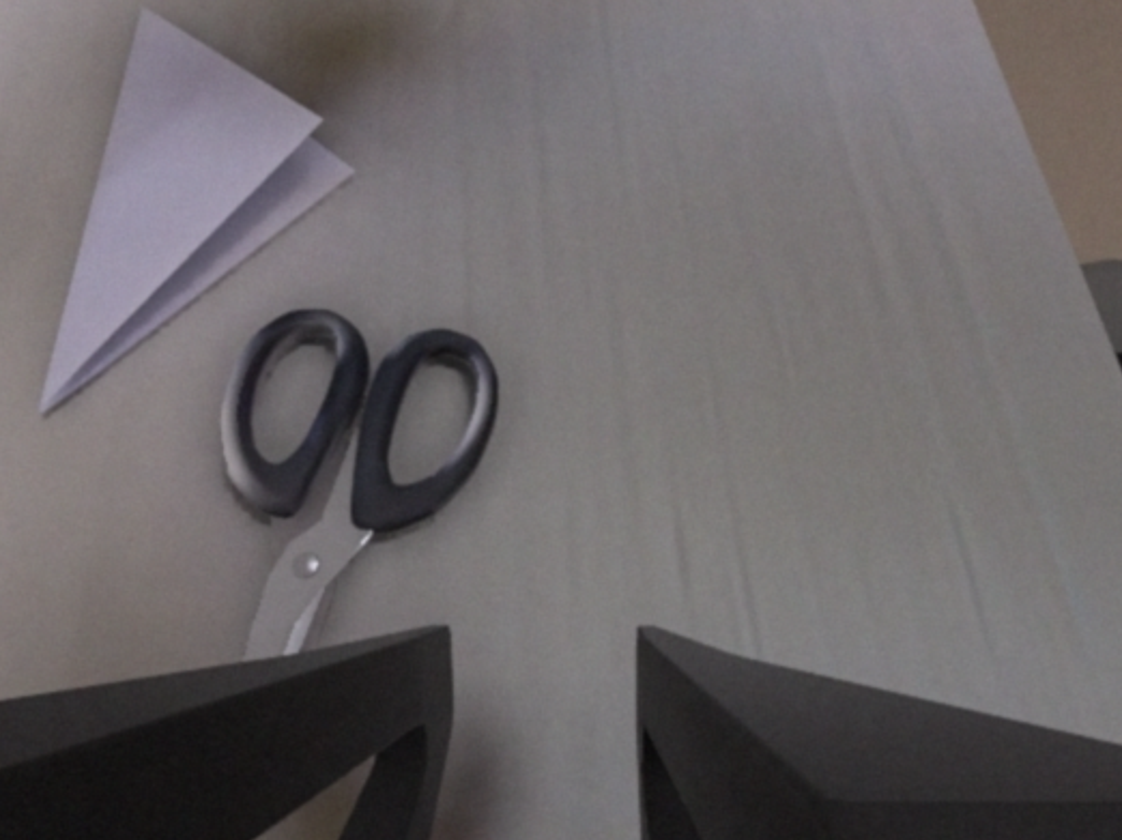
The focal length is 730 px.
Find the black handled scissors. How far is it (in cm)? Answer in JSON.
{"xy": [342, 490], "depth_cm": 16.2}
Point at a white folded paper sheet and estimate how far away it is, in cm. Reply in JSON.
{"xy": [162, 241], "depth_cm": 18.4}
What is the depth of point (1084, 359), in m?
0.18
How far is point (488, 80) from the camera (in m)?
0.22
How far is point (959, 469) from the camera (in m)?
0.17
